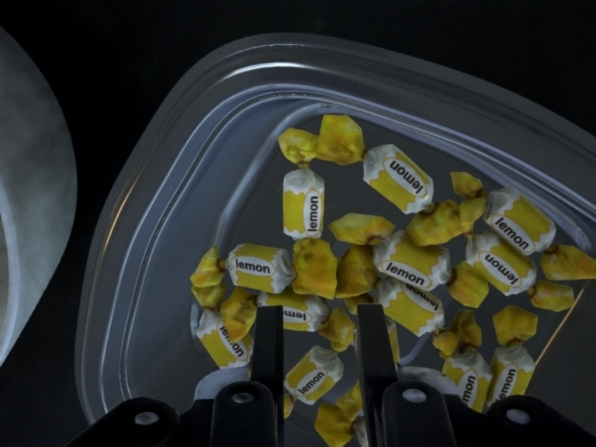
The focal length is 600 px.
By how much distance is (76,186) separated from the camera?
0.21m

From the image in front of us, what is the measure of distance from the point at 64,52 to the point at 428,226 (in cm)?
14.6

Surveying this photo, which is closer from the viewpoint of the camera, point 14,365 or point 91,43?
point 91,43

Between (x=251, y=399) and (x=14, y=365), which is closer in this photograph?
(x=251, y=399)

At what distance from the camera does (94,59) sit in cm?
21.8

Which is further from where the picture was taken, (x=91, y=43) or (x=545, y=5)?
(x=91, y=43)

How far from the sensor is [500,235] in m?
0.20

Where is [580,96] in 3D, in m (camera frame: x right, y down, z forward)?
(0.089, -0.040, 0.188)

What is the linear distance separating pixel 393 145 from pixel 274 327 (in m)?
0.08

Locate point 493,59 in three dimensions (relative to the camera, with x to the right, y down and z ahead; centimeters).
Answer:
(6.2, -5.2, 19.0)

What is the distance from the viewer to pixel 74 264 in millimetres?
251

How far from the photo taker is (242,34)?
20.4cm

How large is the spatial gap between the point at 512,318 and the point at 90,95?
174mm

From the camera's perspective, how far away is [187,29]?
20.7 cm

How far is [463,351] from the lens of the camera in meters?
0.22

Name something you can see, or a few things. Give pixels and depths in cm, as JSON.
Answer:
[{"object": "yellow wrapped sweet", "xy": [299, 220], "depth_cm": 20.7}]

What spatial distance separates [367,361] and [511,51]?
0.11 m

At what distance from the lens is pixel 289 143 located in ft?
0.65
